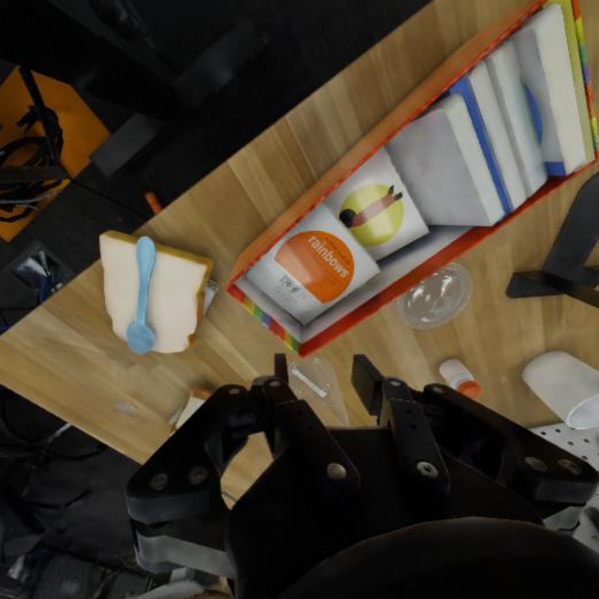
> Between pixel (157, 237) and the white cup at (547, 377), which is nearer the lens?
pixel (157, 237)
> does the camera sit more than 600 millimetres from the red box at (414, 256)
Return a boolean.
false
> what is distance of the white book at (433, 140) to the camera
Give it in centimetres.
around 19.0 centimetres
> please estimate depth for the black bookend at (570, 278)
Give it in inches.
around 13.4 inches
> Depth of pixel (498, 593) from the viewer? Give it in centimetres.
around 2.7 centimetres
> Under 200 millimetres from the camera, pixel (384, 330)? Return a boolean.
false
